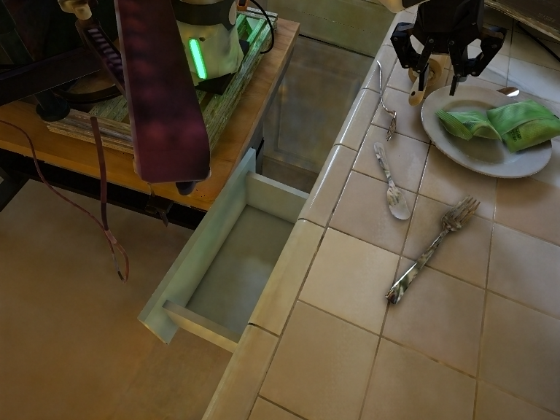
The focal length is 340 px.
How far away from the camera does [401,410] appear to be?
35.6 centimetres

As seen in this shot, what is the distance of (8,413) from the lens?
1087mm

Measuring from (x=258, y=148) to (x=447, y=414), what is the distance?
2.364 feet

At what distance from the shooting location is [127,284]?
1.332m

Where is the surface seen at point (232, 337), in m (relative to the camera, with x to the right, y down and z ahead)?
(-0.064, 0.174, 0.466)

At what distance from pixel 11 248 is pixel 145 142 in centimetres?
161.4

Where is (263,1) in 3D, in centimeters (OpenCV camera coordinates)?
(-5.0, -64.2, 104.7)

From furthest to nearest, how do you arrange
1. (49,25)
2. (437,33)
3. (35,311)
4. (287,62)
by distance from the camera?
(35,311) → (287,62) → (49,25) → (437,33)

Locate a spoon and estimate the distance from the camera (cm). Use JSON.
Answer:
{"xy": [396, 201], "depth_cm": 49.7}

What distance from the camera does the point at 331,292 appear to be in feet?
1.378

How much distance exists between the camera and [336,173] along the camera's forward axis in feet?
1.703

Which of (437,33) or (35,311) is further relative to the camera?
(35,311)

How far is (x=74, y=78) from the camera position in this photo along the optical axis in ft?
1.301

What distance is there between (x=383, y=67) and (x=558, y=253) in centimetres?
43.3

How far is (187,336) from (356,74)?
108.6cm

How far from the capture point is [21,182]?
4.816ft

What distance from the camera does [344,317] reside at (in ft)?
1.327

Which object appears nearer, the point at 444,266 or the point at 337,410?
the point at 337,410

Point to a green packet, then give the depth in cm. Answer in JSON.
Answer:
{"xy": [543, 127], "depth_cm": 54.7}

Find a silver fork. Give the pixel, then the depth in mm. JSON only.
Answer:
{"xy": [396, 294], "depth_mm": 418}
